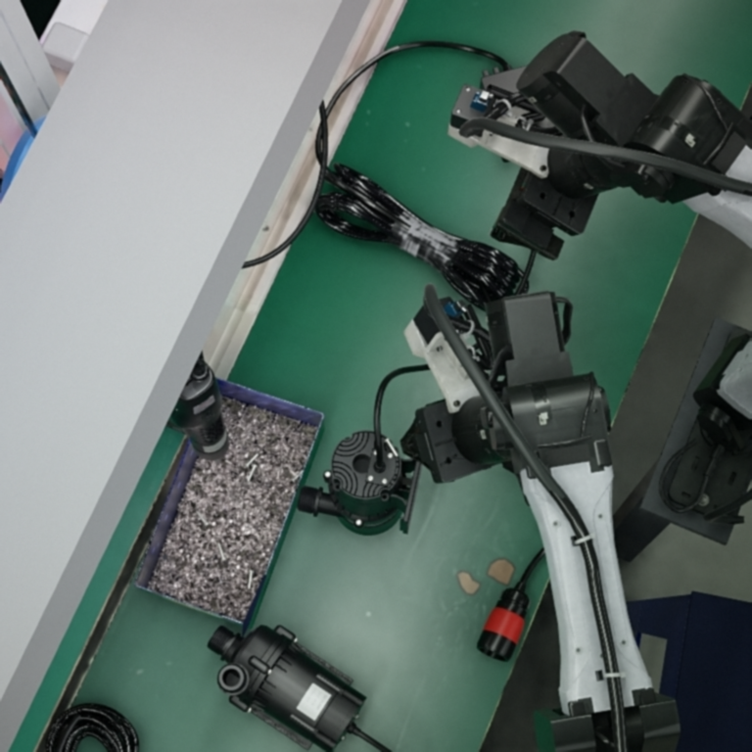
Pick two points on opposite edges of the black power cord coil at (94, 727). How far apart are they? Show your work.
Physical span ≈ 8.3 cm
Edges: (51, 727), (133, 727)
Span in pixels = 133 - 51 = 82 px
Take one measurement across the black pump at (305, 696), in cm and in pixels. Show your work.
Physical span ≈ 17.1 cm
Edges: (212, 635), (359, 732)
Span in pixels = √((359 - 212)² + (732 - 635)²) = 176 px
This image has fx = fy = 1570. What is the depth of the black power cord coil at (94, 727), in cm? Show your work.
Distance from the camera = focal length · physical span / span in pixels = 1570 · 8.3 / 82 = 158.9 cm
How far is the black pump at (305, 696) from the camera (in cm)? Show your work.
Distance from the camera = focal length · physical span / span in pixels = 1570 · 17.1 / 176 = 152.5 cm
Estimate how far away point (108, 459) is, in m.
0.471
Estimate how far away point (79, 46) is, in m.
1.141
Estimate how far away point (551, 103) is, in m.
1.197
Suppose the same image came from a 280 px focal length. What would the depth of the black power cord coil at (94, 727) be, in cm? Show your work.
Distance from the camera = focal length · physical span / span in pixels = 280 · 8.3 / 82 = 28.3 cm
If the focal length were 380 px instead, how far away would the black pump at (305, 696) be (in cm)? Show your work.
Distance from the camera = focal length · physical span / span in pixels = 380 · 17.1 / 176 = 36.9 cm
